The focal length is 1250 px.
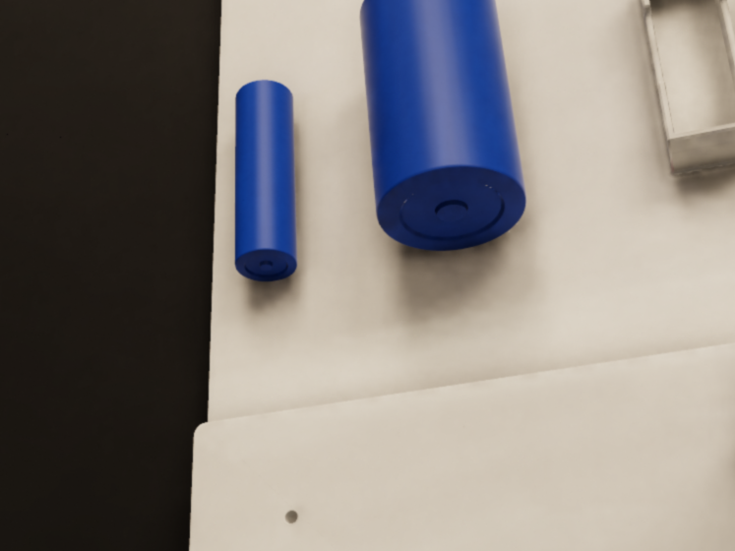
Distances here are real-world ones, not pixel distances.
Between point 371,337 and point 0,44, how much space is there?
16.6cm

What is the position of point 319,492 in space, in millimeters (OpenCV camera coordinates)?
(-10, 44, 251)

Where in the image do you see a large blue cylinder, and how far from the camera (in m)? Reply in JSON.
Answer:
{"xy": [463, 183], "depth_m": 0.264}

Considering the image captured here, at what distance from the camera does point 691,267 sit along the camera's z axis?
10.52 inches

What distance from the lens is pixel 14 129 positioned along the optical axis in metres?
0.354

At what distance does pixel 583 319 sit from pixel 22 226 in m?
0.157

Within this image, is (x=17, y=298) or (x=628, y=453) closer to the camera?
(x=628, y=453)

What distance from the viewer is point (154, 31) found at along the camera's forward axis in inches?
14.06

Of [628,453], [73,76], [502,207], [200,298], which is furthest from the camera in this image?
[73,76]

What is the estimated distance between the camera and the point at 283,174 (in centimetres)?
29.6

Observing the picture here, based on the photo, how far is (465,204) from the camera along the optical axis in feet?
0.886

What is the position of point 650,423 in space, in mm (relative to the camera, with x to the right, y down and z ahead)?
(54, 28, 239)

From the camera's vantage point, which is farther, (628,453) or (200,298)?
(200,298)

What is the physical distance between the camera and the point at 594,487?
0.236m

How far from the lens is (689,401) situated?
9.39 inches

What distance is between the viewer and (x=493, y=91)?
0.893 ft

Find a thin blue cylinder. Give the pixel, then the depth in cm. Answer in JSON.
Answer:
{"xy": [271, 193], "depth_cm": 29.1}

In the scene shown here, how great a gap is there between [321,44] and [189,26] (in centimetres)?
4.8

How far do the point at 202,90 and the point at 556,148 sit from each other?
10.4 centimetres
